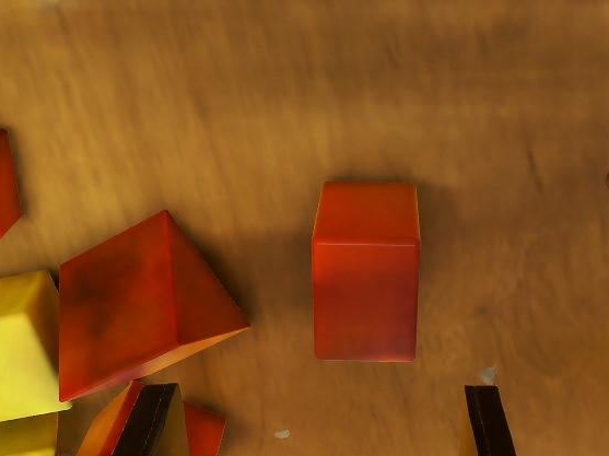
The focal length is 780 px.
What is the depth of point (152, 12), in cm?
20.4
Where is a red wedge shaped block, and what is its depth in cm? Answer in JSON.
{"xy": [140, 329], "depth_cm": 21.0}
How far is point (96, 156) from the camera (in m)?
0.223
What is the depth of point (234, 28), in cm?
20.6
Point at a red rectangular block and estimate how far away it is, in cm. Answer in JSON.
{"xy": [370, 218], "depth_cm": 20.1}
